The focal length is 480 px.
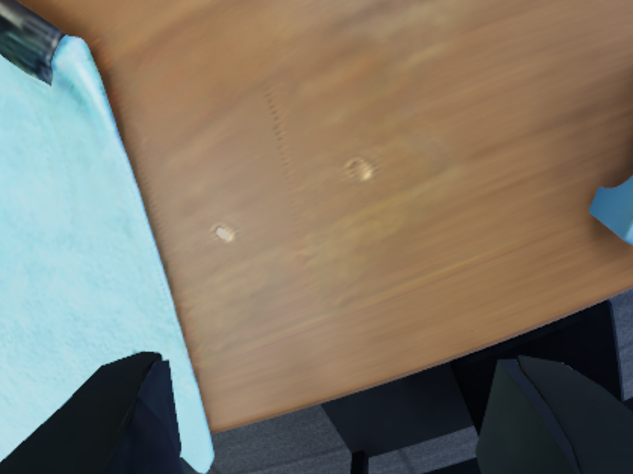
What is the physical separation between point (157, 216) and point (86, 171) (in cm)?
3.2

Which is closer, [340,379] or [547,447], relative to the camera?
[547,447]

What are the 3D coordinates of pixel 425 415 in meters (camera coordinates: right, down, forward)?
(0.210, 0.341, 0.852)

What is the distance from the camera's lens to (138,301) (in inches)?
6.87

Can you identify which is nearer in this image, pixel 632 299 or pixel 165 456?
pixel 165 456

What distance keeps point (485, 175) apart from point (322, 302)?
0.07 metres

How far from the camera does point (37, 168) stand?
6.28 inches

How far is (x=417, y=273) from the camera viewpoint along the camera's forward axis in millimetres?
162

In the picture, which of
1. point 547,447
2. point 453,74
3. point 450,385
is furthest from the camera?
point 450,385

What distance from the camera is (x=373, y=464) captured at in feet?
3.62

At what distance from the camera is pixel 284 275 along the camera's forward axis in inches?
6.58

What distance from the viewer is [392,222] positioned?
0.16 metres

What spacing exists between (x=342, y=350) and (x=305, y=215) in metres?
0.06

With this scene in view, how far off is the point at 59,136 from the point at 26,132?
0.02 metres

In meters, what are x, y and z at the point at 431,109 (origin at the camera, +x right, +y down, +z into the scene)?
(0.035, -0.040, 0.142)

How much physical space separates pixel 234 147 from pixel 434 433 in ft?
2.84

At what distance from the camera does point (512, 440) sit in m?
0.06

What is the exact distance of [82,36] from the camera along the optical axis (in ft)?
0.47

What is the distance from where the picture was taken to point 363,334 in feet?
0.56

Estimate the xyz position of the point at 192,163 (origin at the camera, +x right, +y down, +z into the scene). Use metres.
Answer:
(-0.042, -0.025, 0.156)

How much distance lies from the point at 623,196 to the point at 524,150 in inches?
1.39

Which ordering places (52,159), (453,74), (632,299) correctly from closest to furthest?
(453,74) → (52,159) → (632,299)

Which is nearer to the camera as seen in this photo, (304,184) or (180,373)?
(304,184)
